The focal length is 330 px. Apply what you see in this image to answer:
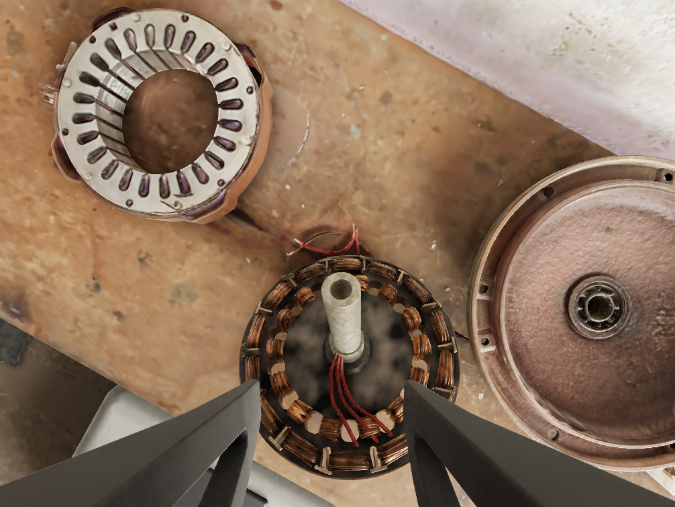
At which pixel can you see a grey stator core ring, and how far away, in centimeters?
(110, 45), 23.2 centimeters

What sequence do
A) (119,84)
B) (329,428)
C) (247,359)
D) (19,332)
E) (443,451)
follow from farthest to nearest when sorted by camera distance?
(19,332) → (119,84) → (247,359) → (329,428) → (443,451)

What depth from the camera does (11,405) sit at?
75.4cm

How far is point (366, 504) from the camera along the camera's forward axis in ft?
0.817

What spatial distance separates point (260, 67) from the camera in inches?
8.94

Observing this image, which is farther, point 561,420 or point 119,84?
point 119,84

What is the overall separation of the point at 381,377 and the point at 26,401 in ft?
3.121

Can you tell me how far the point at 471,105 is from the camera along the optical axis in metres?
0.255

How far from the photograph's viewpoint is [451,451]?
0.063 metres

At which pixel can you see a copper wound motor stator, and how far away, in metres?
(339, 341), 0.173 metres

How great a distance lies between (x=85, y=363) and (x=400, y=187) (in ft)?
0.901

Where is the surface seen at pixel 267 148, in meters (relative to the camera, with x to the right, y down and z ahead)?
(-0.053, -0.079, 0.250)

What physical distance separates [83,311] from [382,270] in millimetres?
227

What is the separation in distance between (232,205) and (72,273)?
135mm

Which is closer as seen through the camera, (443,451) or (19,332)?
(443,451)

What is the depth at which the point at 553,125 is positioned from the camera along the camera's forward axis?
25.4 cm

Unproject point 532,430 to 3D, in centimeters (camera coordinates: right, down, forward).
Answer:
(12.9, 11.7, 21.9)

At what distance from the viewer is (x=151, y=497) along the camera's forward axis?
4.8 centimetres

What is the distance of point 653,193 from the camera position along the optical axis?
0.218 m
